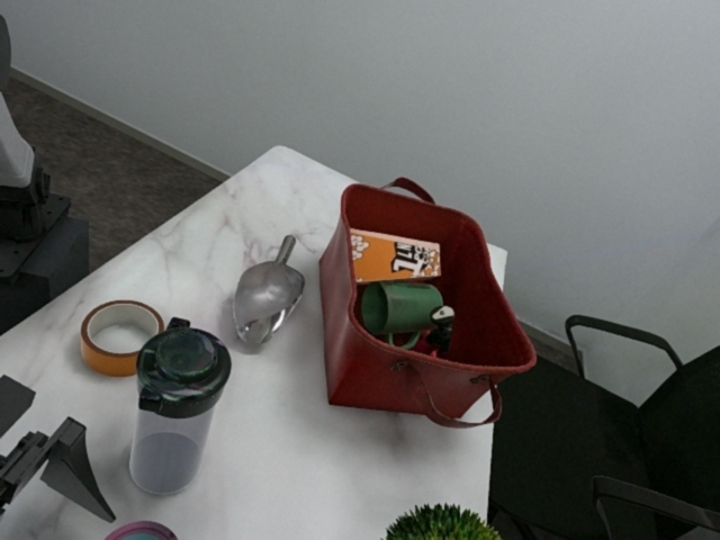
<question>What's the camera depth reading for the clear container @ (168, 395), in feet? Leave out the unit.</question>
<answer>1.3</answer>
<question>Where along the depth axis is the silver metal scoop @ (267, 309), counting from the camera, in feet? Leave out the unit.</question>
<answer>2.5</answer>
<question>Checking: how far is the orange tape roll @ (132, 315) from my camera right now, in feet? Leave out the unit.</question>
<answer>2.1</answer>
